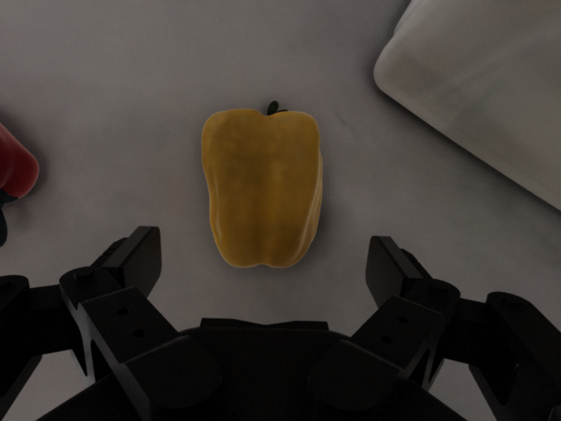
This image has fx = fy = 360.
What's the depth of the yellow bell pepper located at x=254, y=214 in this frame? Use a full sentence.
The camera's distance to the yellow bell pepper located at x=254, y=214 comes out to 18.8cm.
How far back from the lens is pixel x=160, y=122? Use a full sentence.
Pixel x=160, y=122 lies at roughly 23.6cm from the camera.
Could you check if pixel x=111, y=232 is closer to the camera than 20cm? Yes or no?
no
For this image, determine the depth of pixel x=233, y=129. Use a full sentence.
Pixel x=233, y=129 sits 17.8cm from the camera.
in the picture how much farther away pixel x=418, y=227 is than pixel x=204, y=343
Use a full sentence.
The distance from the camera to pixel x=418, y=227 minus the distance to pixel x=204, y=343 comes out to 16.9cm.
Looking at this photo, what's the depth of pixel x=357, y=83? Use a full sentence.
The camera's distance to pixel x=357, y=83 comes out to 23.9cm.
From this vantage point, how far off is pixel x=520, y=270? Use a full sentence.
From where the picture was taken, pixel x=520, y=270 is about 25.2cm away.
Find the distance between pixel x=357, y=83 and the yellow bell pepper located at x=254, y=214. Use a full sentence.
Pixel x=357, y=83 and the yellow bell pepper located at x=254, y=214 sit about 11.9cm from each other.
